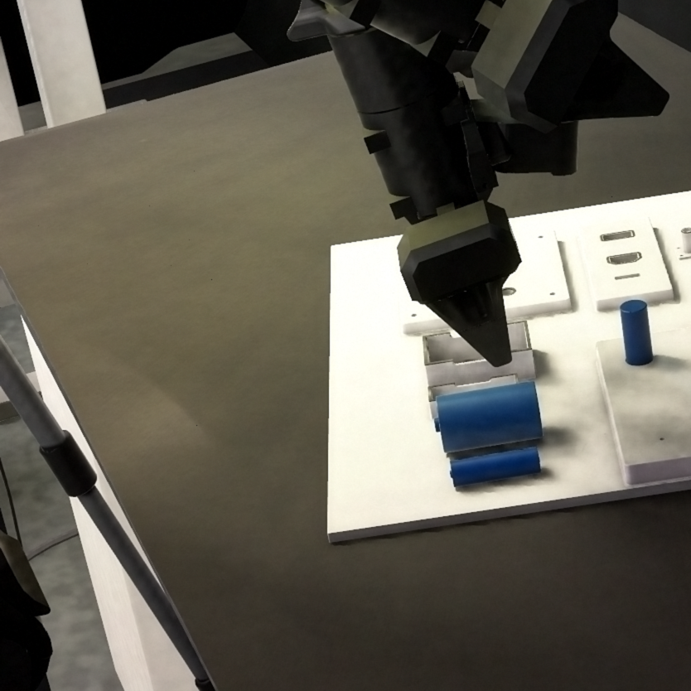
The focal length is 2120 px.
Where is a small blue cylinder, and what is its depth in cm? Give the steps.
Pixel: (480, 466)
Endpoints: (449, 474), (539, 459)
Size in the image = √((539 − 449)² + (474 − 459)²) = 91 px
Physical size ≈ 5.0 cm
Distance = focal length × physical size ÷ size in the image = 2120 × 5.0 ÷ 91 = 116.5 cm
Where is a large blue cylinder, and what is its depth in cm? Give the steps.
Pixel: (463, 432)
Endpoints: (435, 425), (539, 408)
Size in the image = √((539 − 435)² + (425 − 408)²) = 105 px
Physical size ≈ 6.1 cm
Distance = focal length × physical size ÷ size in the image = 2120 × 6.1 ÷ 105 = 123.2 cm
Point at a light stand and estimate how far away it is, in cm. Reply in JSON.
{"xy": [17, 387], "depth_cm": 184.3}
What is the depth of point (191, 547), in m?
1.184
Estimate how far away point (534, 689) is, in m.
1.020
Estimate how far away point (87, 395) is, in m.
1.371
